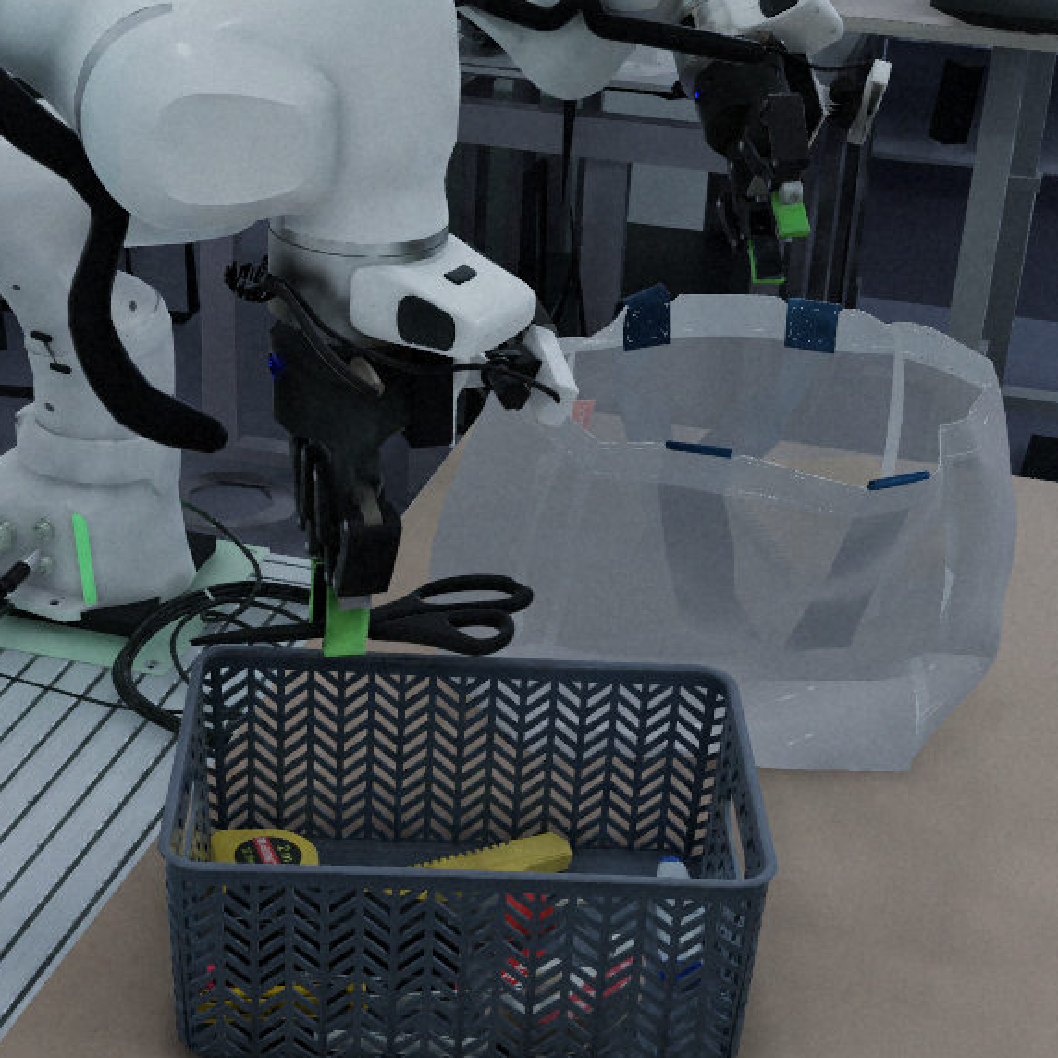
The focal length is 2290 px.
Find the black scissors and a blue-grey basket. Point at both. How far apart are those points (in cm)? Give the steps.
Black scissors: at (402, 618), depth ≈ 123.3 cm
Blue-grey basket: at (664, 1023), depth ≈ 113.4 cm
Difference across the image ≈ 24.4 cm
Depth difference = 123.3 - 113.4 = 9.9 cm
Total distance = √(difference across the image² + depth difference²) = √(24.4² + 9.9²) = 26.3 cm
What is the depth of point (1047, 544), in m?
1.706
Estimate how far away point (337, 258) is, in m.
1.084
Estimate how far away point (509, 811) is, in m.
1.315
